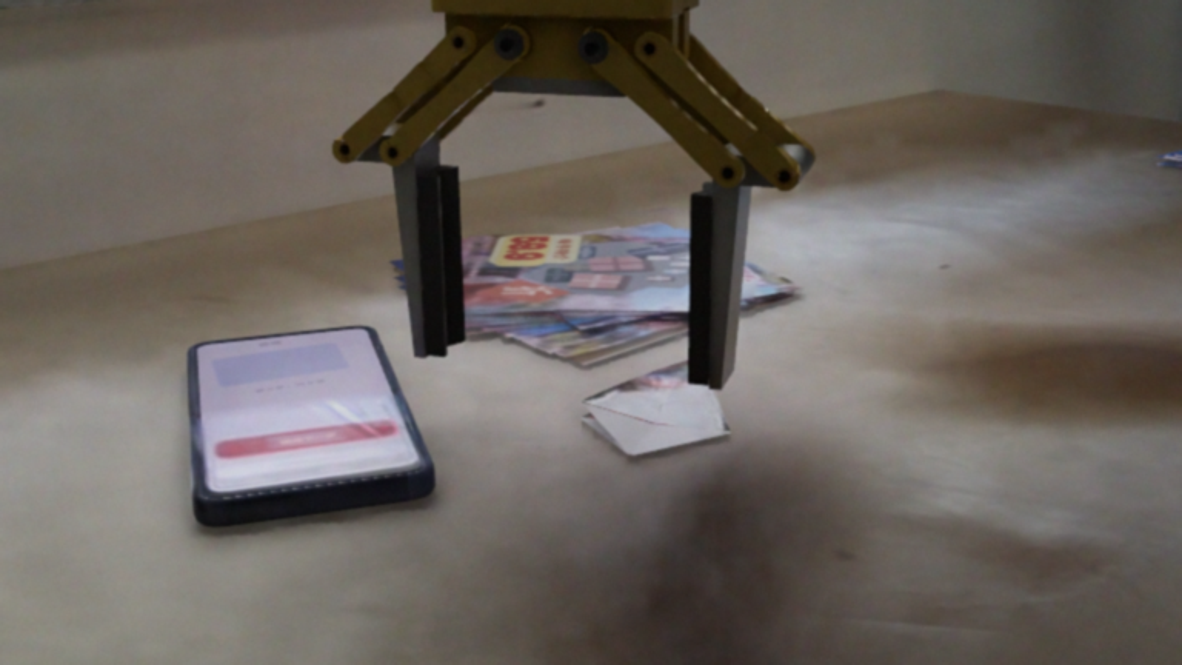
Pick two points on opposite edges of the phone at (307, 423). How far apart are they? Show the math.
True span ≈ 7.9 cm
Edge pixels: (189, 437), (410, 412)
Span in the image = √((410 − 189)² + (437 − 412)²) = 222 px
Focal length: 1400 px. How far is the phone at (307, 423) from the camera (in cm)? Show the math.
Distance from the camera = focal length × true span / span in the image = 1400 × 7.9 / 222 = 49.8 cm
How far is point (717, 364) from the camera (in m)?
0.479
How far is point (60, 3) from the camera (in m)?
0.718
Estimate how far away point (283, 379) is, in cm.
54.9
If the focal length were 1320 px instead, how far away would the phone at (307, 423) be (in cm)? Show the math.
Distance from the camera = focal length × true span / span in the image = 1320 × 7.9 / 222 = 47.0 cm
